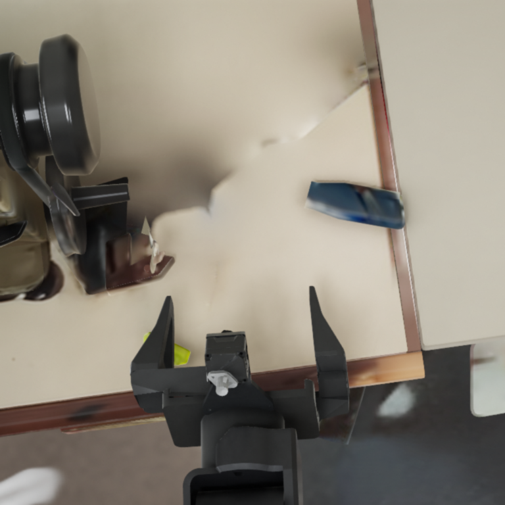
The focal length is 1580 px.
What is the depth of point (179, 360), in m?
1.15
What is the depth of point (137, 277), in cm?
116.2
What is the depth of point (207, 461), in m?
1.04
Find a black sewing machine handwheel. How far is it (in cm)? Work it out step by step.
Location: (60, 112)
Endpoints: (43, 40), (66, 175)
Size in the image = √((66 - 43)² + (175 - 40)²) = 137 px
Actual size ≈ 8.6 cm
Depth = focal length × actual size / size in the image = 1580 × 8.6 / 137 = 99.2 cm
